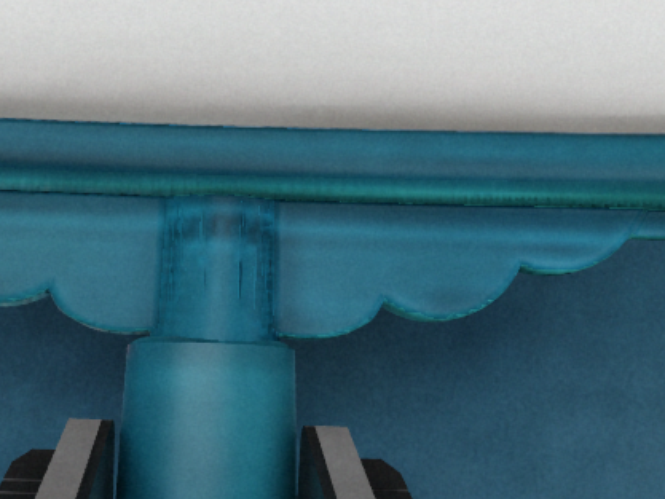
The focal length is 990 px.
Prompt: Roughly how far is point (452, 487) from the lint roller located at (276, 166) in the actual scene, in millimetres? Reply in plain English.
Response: From point (452, 487) to the lint roller located at (276, 166) it is 124 millimetres.

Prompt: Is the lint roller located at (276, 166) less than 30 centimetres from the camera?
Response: Yes

